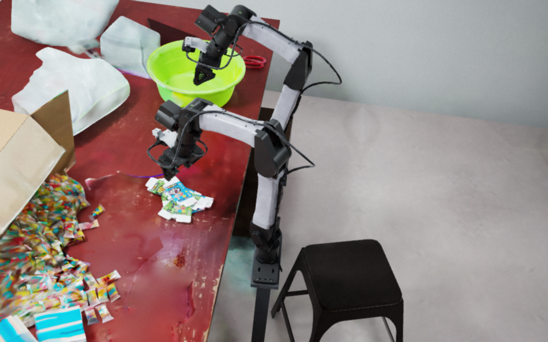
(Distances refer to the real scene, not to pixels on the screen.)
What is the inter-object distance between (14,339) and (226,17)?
3.512 feet

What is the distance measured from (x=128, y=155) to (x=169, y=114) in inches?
20.56

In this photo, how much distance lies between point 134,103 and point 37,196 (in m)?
0.64

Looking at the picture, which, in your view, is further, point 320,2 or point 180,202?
point 320,2

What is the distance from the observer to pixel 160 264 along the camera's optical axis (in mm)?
2096

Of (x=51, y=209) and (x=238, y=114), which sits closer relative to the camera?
(x=51, y=209)

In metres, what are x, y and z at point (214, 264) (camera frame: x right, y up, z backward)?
(-0.173, -0.274, -2.112)

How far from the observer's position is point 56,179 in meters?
2.25

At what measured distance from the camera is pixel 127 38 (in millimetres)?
2822

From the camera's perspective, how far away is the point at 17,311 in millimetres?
1886

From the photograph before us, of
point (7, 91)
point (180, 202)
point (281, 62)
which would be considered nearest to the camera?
point (180, 202)

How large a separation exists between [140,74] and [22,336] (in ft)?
4.42

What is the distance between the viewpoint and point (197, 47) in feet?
7.34

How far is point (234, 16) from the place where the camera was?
7.020 feet

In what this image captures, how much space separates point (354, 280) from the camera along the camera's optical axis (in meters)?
2.44

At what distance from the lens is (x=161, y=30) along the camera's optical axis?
3.08 metres

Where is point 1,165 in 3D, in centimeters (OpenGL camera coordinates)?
(-72.7, 1.4, -193.4)
